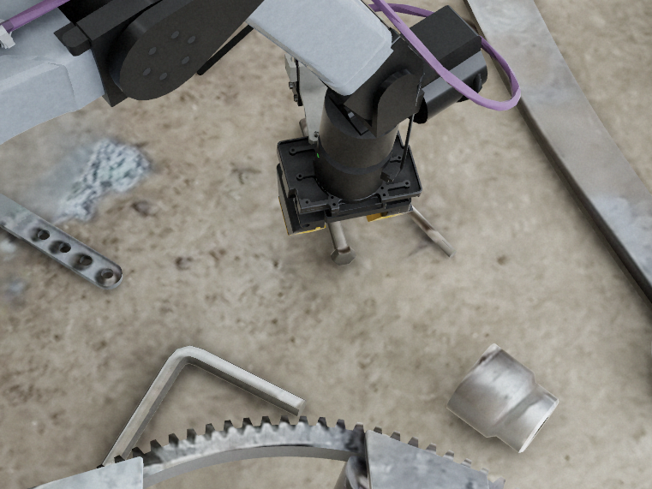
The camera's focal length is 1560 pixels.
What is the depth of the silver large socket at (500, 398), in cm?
120.4
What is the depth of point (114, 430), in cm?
122.2
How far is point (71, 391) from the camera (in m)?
1.235
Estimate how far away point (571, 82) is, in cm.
143.4
